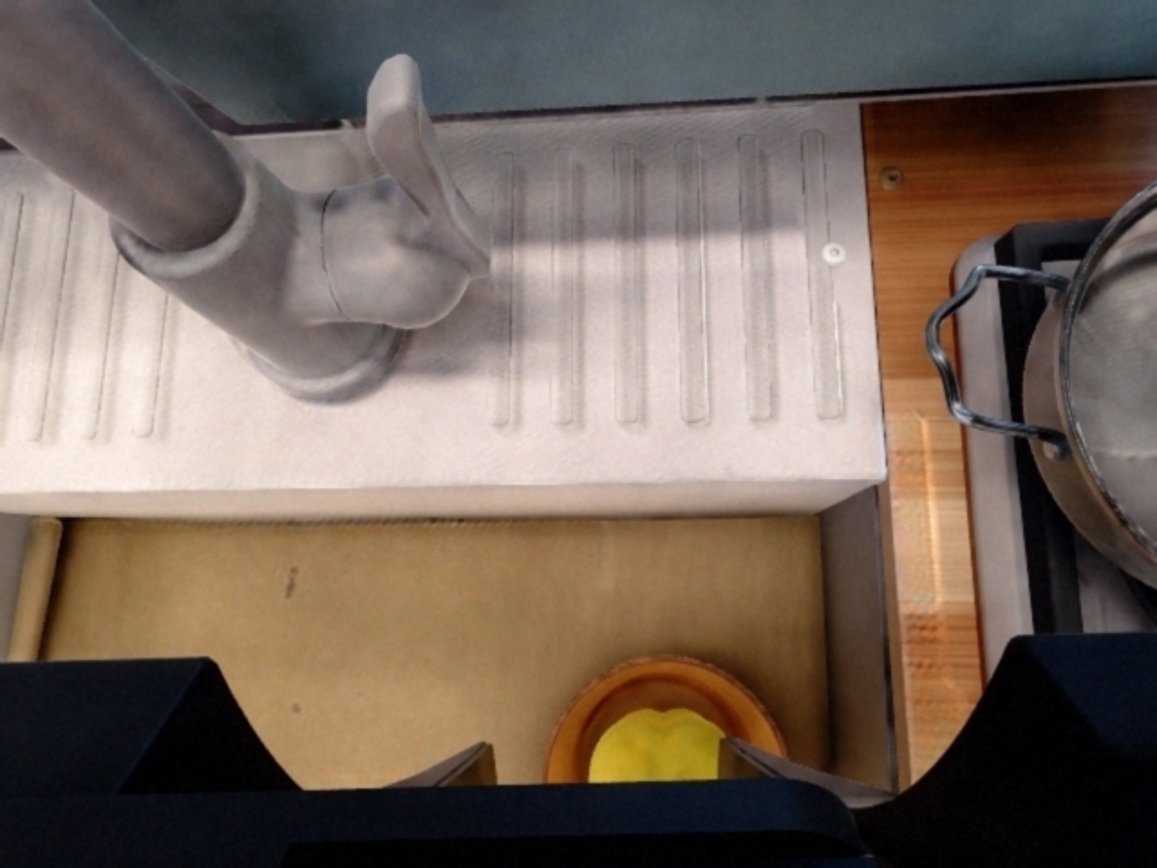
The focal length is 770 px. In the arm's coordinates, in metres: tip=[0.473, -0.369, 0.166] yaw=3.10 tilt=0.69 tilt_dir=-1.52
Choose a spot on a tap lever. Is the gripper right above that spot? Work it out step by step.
Tap lever: at (434, 248)
Going straight down, the gripper lands at: (629, 679)
Offset right in the picture ≈ -0.035 m
Offset up in the picture ≈ 0.110 m
Picture right, in the arm's axes = (cos(yaw), sin(yaw)) = (cos(3.10), sin(3.10)) = (-0.999, 0.042)
Picture up, in the arm's axes = (-sin(yaw), cos(yaw)) = (-0.042, -0.999)
Move = offset right × picture right + offset up × picture up = -0.035 × (-0.999, 0.042) + 0.110 × (-0.042, -0.999) = (0.030, -0.111) m
Goal = tip + move = (0.473, -0.369) + (0.030, -0.111) = (0.503, -0.480) m
Distance to move = √(0.030² + (-0.111)²) = 0.115 m
Lined up (within 0.02 m)? 0.115 ≥ 0.02, so no
